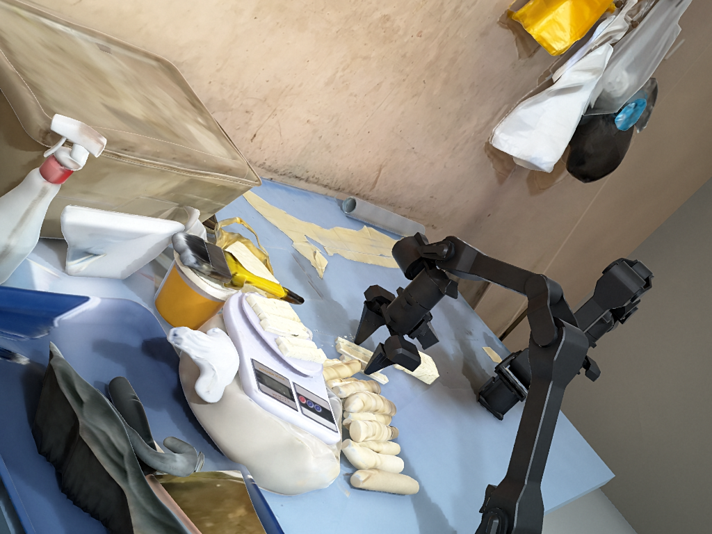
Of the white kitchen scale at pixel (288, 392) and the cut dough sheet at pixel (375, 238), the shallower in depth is the white kitchen scale.
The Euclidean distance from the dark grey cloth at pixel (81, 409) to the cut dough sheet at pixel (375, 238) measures 130 cm.
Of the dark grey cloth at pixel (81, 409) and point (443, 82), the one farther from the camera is point (443, 82).
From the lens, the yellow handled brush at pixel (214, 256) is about 111 cm away.
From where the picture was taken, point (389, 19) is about 164 cm away.
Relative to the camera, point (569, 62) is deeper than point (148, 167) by 110 cm.
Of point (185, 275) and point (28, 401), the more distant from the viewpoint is point (185, 275).
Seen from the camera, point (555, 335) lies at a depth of 112 cm.
